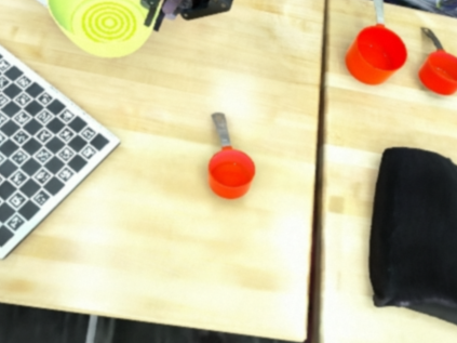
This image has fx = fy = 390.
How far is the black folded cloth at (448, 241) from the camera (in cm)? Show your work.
Actual size ~ 21.4 cm
Endpoints: (440, 319), (456, 164)
Size in the image = sqrt((456 - 440)**2 + (319 - 164)**2) = 156 px
Depth = focal length * actual size / size in the image = 390 * 21.4 / 156 = 53.5 cm
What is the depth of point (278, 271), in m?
0.515
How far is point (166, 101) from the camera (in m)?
0.580
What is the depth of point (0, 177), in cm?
49.2
